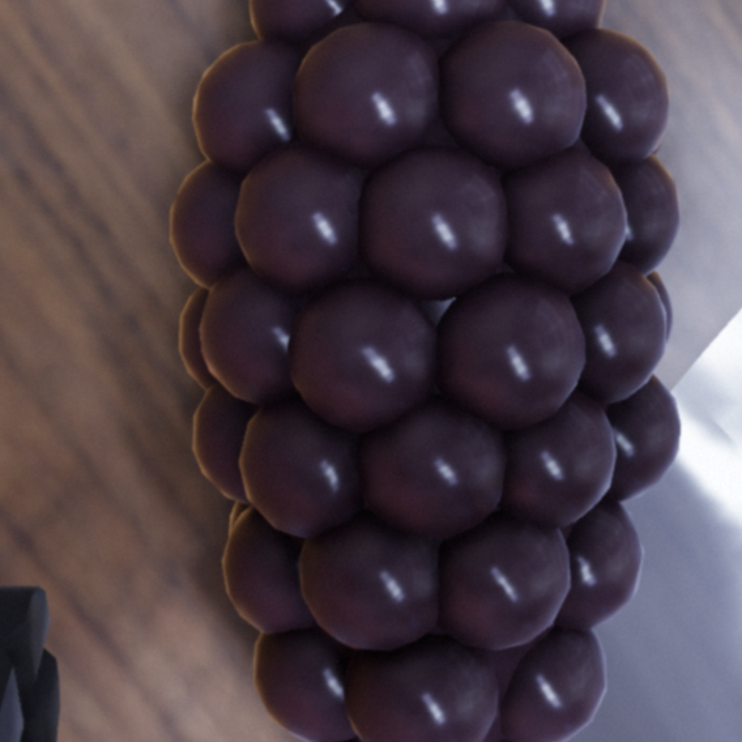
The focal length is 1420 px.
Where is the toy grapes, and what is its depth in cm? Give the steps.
Location: (463, 312)
Edges: (177, 256), (667, 253)
Size in the image = √((667 − 177)² + (256 − 253)²) = 490 px
Real size ≈ 5.7 cm
Distance = focal length × real size / size in the image = 1420 × 5.7 / 490 = 16.5 cm
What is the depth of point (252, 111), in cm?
15.9
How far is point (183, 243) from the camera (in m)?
0.166
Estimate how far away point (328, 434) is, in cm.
15.5
